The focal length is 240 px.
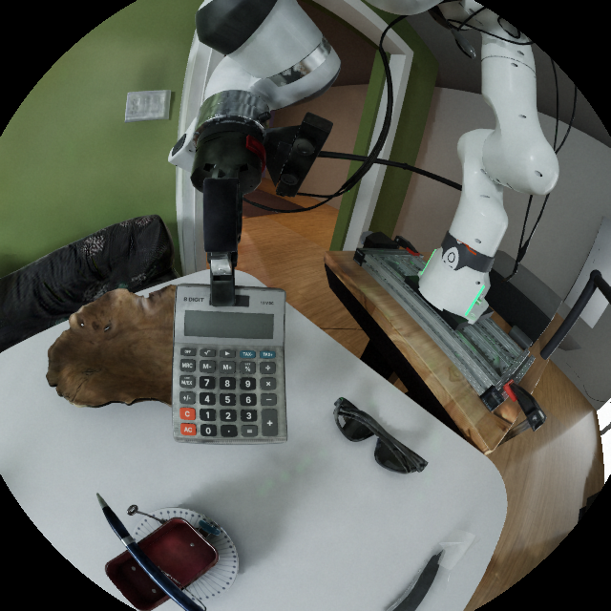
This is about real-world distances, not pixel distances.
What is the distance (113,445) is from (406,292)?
0.578 m

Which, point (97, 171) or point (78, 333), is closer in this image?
point (78, 333)

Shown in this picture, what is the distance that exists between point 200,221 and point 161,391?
0.854m

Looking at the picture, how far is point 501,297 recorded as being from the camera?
571 millimetres

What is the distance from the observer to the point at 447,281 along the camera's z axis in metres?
0.416

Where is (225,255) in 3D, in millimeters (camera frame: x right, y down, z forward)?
(-64, -40, 183)

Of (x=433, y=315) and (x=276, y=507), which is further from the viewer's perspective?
(x=433, y=315)

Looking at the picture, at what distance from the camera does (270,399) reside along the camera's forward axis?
196mm

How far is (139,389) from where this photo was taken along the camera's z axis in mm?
234

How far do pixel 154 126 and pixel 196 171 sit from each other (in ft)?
2.716

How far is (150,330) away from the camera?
0.327 m

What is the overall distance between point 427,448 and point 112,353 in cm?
47.5

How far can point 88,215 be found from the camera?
1.954 feet

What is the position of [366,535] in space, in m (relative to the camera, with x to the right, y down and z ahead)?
(0.066, 0.251, 0.171)

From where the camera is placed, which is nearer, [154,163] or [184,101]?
[184,101]

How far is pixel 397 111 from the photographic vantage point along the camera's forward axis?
51.25 inches

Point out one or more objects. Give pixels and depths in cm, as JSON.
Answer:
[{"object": "red toy wagon", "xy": [173, 542], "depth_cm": 10.3}, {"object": "calculator", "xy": [215, 384], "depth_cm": 18.9}, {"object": "black sunglasses", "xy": [410, 462], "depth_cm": 23.0}]

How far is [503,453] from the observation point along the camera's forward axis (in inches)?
35.24
